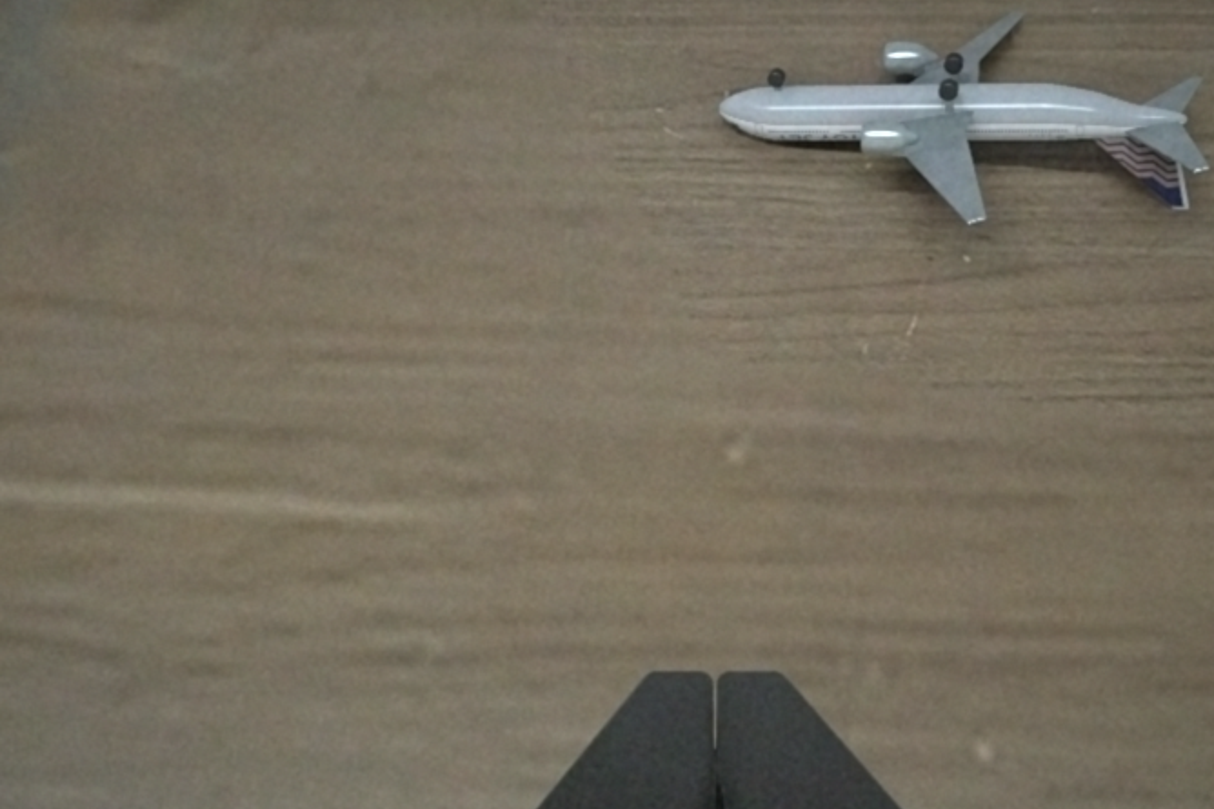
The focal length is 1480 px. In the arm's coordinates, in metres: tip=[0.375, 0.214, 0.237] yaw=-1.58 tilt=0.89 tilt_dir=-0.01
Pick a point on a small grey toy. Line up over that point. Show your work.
Small grey toy: at (1040, 111)
Spot straight below the gripper: below the picture
Error right in the picture ~ 0.102 m
Error up in the picture ~ 0.255 m
Picture right, in the arm's axes = (cos(yaw), sin(yaw)) = (cos(-1.58), sin(-1.58)) = (-0.009, -1.000)
Picture up, in the arm's axes = (-sin(yaw), cos(yaw)) = (1.000, -0.009)
Move = error right * picture right + error up * picture up = 0.102 * (-0.009, -1.000) + 0.255 * (1.000, -0.009) = (0.254, -0.104) m
New position = tip + move = (0.375, 0.214) + (0.254, -0.104) = (0.629, 0.110) m
Distance to move = sqrt(0.254**2 + (-0.104)**2) = 0.274 m
Already lined up (within 0.02 m)? 0.274 >= 0.02, so no
